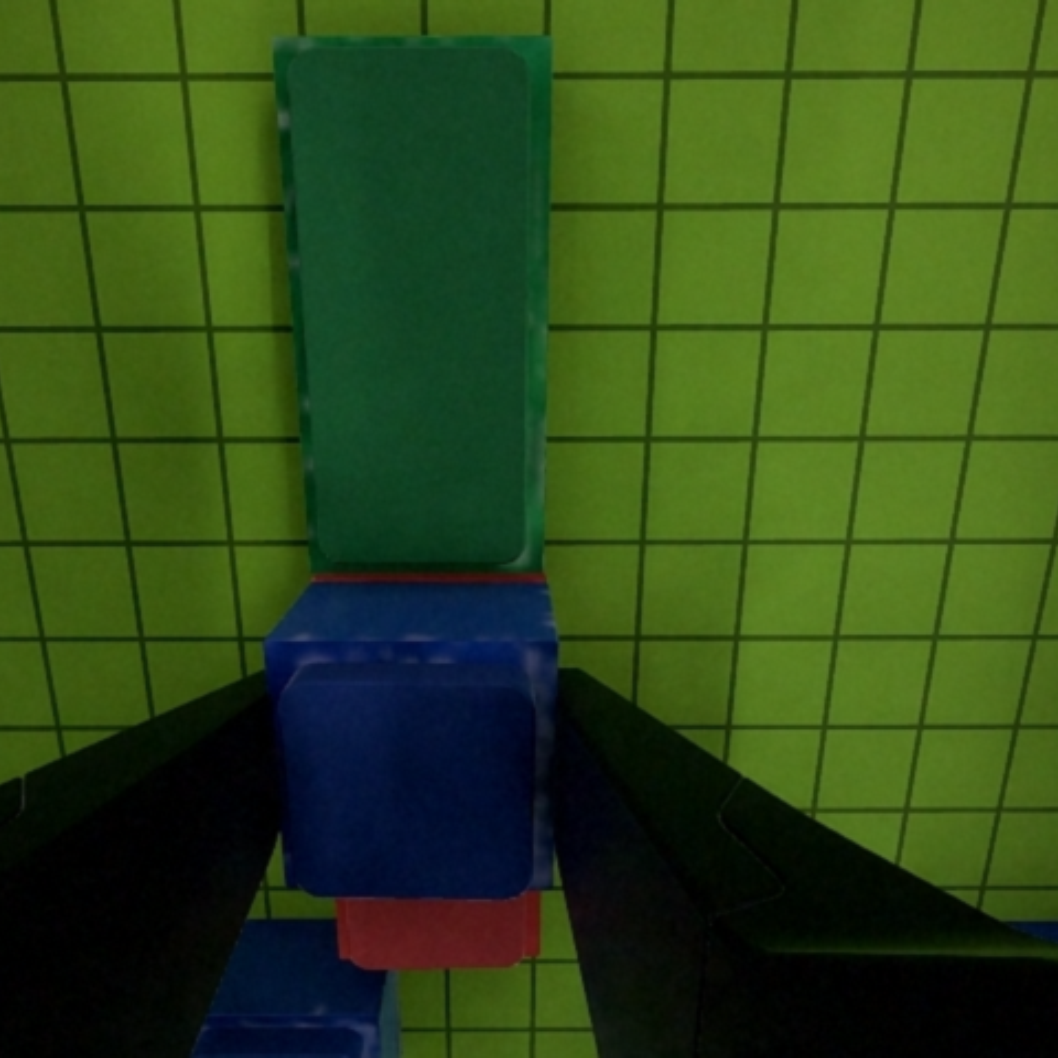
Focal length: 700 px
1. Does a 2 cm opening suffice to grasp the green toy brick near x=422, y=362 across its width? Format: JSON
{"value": false}
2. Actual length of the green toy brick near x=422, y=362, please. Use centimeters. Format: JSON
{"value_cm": 6.0}
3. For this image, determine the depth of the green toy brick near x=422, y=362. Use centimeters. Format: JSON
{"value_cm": 8.4}
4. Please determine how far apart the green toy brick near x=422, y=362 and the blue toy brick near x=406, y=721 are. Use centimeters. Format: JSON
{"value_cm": 4.1}
